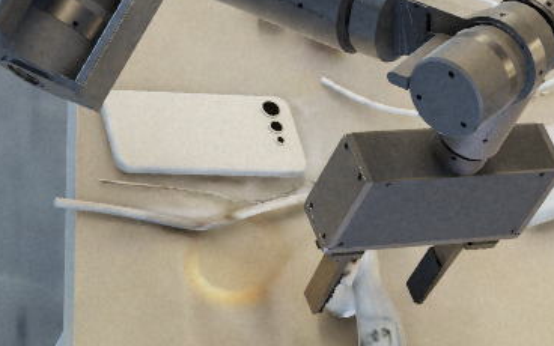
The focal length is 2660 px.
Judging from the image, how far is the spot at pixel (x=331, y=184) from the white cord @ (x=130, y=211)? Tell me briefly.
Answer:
0.21 m
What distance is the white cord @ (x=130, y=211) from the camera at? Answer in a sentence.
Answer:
The camera is 1.99 m from the white cord @ (x=130, y=211).
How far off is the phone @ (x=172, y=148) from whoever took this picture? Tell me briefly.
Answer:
Around 2.04 m.
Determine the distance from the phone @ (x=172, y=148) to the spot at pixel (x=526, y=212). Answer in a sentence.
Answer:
My estimate is 0.29 m.
